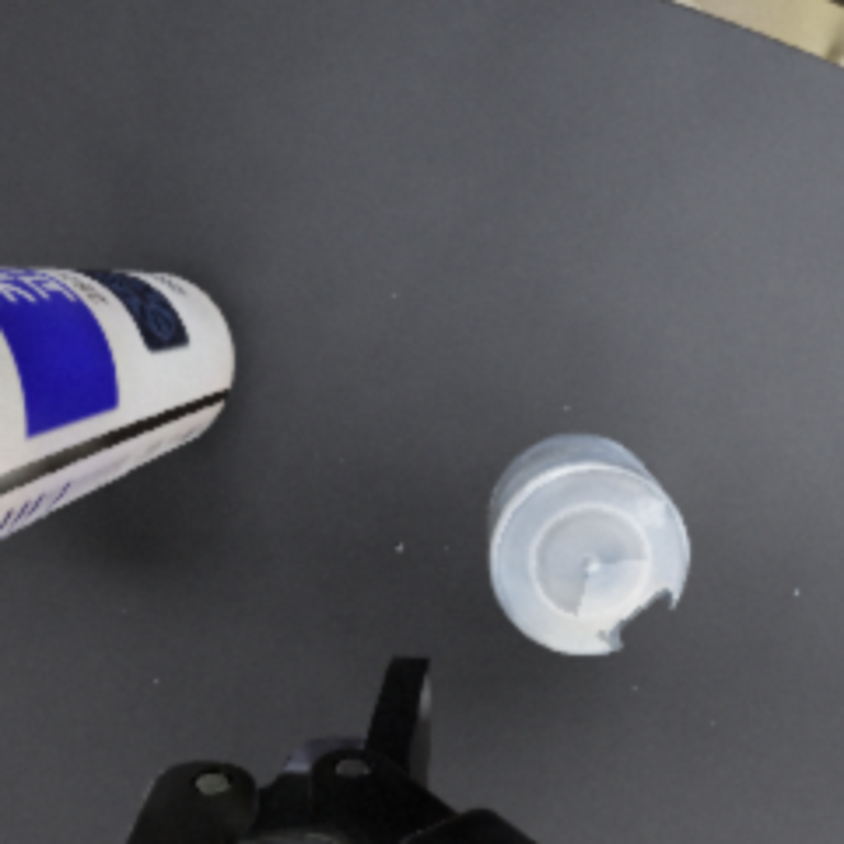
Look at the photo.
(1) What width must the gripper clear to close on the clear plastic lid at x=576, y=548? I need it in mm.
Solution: 56
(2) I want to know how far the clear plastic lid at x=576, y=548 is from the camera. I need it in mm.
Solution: 244
